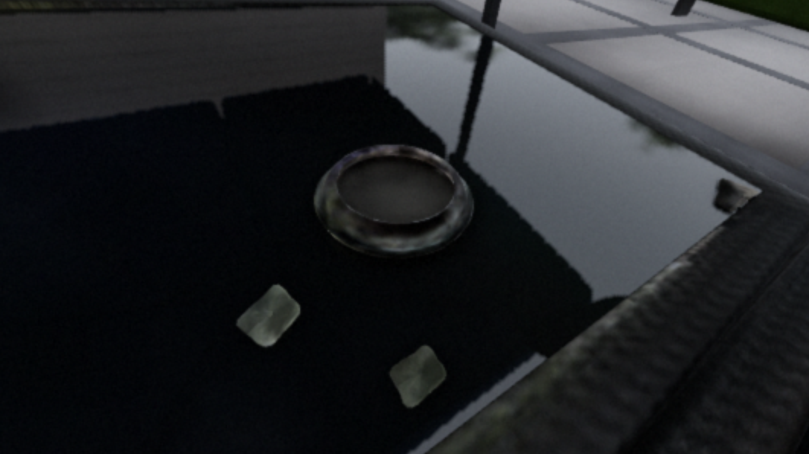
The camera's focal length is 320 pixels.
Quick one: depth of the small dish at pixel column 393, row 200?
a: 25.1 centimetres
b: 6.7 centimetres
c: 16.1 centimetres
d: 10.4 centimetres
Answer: a
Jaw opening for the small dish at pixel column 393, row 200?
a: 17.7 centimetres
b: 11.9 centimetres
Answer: b
